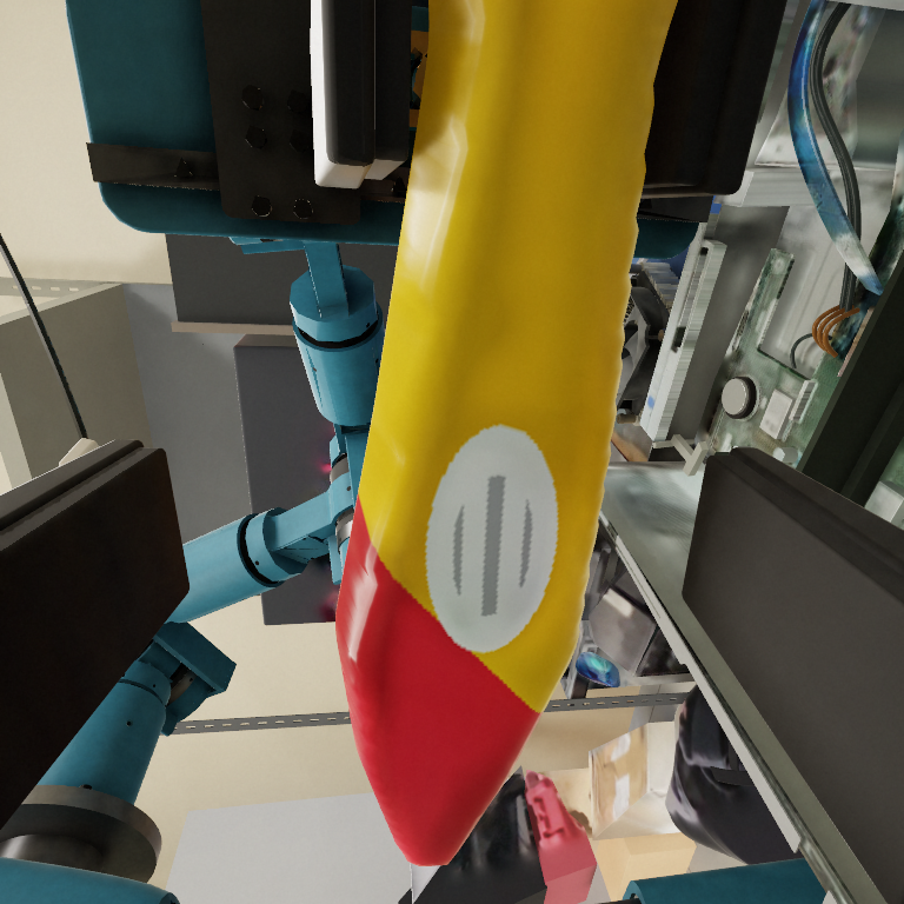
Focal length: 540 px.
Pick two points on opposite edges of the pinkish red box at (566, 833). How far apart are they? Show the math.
Actual size ≈ 16.7 cm
Edges: (534, 840), (584, 830)
Size in the image = √((584 - 534)² + (840 - 830)²) = 51 px
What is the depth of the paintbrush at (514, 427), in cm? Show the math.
Actual size ≈ 2.7 cm
Edges: (374, 406), (609, 442)
Size in the image = √((609 - 374)² + (442 - 406)²) = 238 px
Distance = focal length · actual size / size in the image = 540 · 2.7 / 238 = 6.1 cm
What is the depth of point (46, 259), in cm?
121.1
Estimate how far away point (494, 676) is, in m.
0.075
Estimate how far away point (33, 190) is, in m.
1.153
